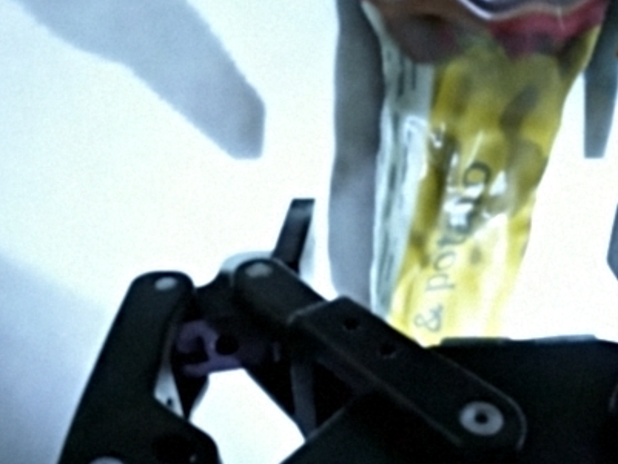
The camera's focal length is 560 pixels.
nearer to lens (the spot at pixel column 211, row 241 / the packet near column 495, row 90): the packet near column 495, row 90
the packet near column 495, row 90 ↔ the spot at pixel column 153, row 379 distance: 10.1 centimeters
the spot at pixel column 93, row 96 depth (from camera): 16.5 centimeters
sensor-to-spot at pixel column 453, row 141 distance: 13.2 centimeters
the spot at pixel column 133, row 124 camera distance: 17.0 centimeters
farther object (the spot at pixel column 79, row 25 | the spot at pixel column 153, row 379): the spot at pixel column 79, row 25
